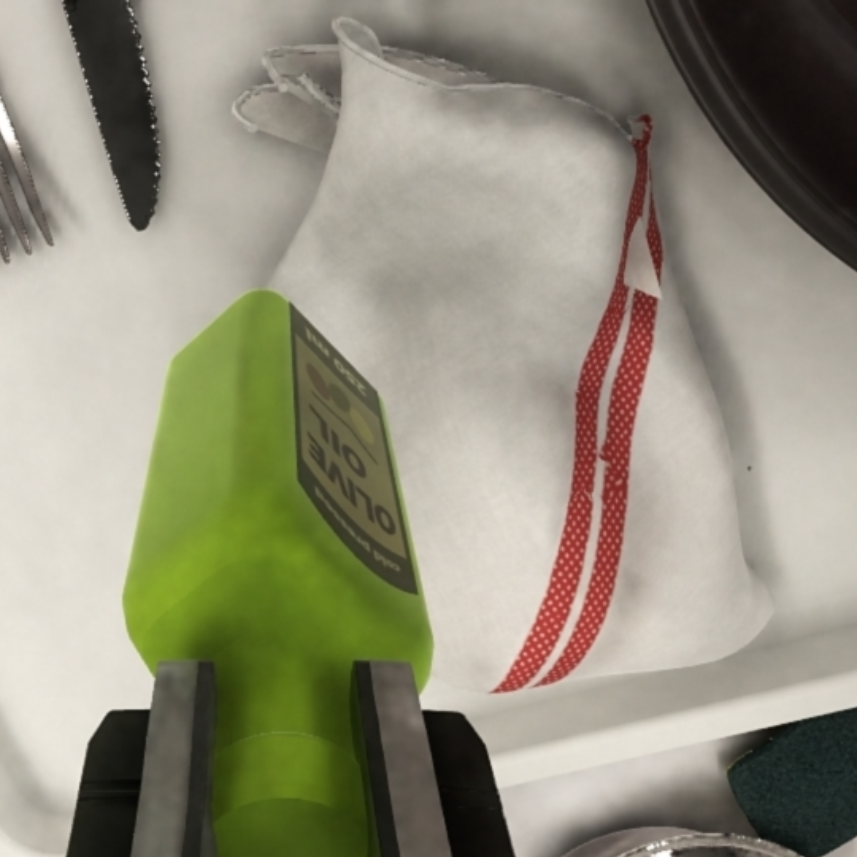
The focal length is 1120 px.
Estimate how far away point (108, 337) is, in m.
0.31
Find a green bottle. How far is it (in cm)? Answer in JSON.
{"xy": [297, 581], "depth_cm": 13.7}
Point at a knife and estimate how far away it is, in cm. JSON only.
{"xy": [96, 38], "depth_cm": 27.3}
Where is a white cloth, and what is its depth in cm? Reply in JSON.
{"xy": [465, 272], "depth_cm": 26.1}
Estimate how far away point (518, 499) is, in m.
0.27
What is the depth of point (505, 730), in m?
0.35
